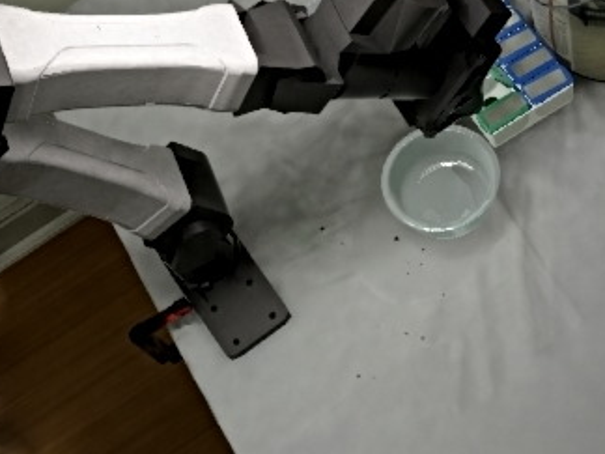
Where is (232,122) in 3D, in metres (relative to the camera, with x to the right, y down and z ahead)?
(-0.069, -0.103, 1.162)

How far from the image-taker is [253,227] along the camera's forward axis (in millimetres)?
1112

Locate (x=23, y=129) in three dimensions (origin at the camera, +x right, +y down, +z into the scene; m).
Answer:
(-0.197, -0.068, 0.829)

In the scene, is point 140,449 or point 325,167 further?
point 140,449

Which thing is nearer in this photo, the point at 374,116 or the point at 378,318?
the point at 378,318

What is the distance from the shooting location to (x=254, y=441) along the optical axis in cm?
102.9

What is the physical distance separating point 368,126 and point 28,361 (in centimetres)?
103.6

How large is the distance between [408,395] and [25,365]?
3.615ft

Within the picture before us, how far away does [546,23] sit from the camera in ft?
3.462

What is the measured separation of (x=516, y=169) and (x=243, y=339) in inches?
11.41

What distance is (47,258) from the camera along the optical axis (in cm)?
203.1

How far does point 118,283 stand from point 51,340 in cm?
14.6

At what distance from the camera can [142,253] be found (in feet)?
3.711

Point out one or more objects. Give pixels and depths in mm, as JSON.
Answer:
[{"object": "translucent bowl", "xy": [462, 159], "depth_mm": 1076}]

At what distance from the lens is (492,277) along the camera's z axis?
3.386 feet

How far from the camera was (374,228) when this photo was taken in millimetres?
1080

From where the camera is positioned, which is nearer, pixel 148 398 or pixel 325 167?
pixel 325 167

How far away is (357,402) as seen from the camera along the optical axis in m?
1.020
